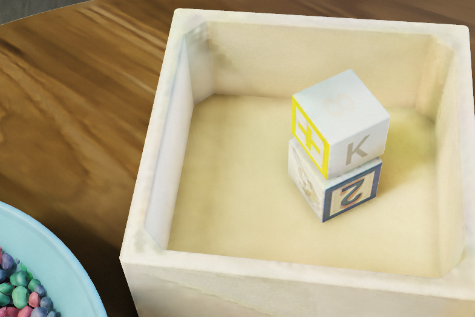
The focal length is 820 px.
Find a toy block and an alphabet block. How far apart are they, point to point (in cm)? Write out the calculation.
Toy block: at (319, 124), depth ≈ 33.2 cm
Alphabet block: at (349, 188), depth ≈ 35.7 cm
Difference in the image plane ≈ 3.3 cm
Depth difference = 35.7 - 33.2 = 2.5 cm
Distance = sqrt(difference in the image plane^2 + depth difference^2) = sqrt(3.3^2 + 2.5^2) = 4.1 cm
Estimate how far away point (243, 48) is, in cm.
38.9
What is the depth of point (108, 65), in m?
0.446
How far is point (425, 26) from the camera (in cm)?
36.5
